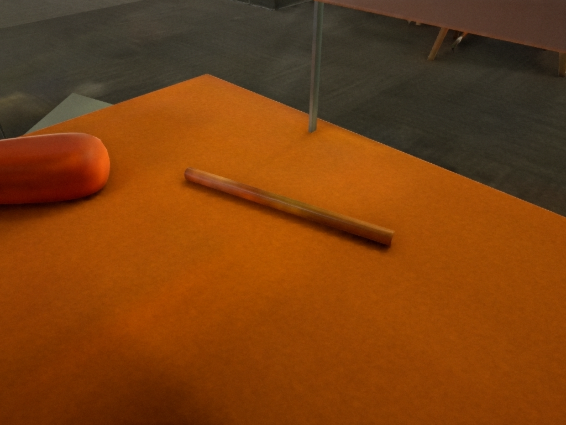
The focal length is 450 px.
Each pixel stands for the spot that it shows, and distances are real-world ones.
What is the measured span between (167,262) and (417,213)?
0.138m

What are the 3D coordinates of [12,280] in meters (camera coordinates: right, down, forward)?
(-0.126, 0.032, 0.209)

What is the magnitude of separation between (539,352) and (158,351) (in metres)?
0.153

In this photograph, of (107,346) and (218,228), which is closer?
(107,346)

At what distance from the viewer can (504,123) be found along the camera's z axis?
5.168 feet

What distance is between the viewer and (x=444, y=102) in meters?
1.713

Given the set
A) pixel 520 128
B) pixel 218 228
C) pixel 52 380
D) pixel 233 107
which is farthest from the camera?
pixel 520 128

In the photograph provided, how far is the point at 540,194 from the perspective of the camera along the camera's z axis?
1.234m

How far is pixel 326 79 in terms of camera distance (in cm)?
188.9

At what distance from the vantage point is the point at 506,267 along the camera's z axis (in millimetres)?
218

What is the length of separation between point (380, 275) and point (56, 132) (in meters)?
0.255

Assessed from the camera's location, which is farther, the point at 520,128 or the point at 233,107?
the point at 520,128

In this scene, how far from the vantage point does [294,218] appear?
0.247m

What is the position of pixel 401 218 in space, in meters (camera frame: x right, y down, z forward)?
(0.066, 0.004, 0.248)

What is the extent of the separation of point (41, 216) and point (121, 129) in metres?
0.104

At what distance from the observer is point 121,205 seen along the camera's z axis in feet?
0.839

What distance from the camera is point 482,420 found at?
157 millimetres
